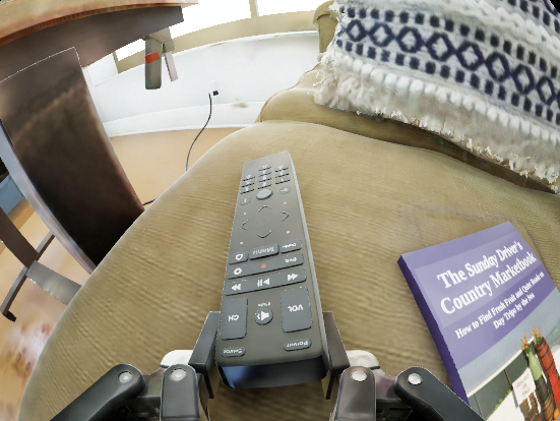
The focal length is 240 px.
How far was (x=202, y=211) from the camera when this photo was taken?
0.639ft

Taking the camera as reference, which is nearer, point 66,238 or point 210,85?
point 66,238

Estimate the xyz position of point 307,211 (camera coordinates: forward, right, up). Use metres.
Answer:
(0.192, 0.022, 0.000)

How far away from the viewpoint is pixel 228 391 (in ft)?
0.32

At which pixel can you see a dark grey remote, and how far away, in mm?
(264, 228), 135 mm

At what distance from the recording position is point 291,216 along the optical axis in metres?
0.14

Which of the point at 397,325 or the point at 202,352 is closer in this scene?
the point at 202,352

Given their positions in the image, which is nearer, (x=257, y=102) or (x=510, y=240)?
(x=510, y=240)

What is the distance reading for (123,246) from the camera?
0.17 meters

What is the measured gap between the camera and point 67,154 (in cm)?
15.7

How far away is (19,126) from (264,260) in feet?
0.71

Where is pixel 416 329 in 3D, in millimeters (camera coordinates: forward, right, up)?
(120, 84, -72)

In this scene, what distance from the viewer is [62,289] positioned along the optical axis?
1.931 ft

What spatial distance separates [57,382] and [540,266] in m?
0.40

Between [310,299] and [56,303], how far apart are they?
3.779 feet

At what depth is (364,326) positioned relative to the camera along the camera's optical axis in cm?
12.3

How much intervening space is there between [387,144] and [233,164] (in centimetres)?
21.1

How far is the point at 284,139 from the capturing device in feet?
0.98
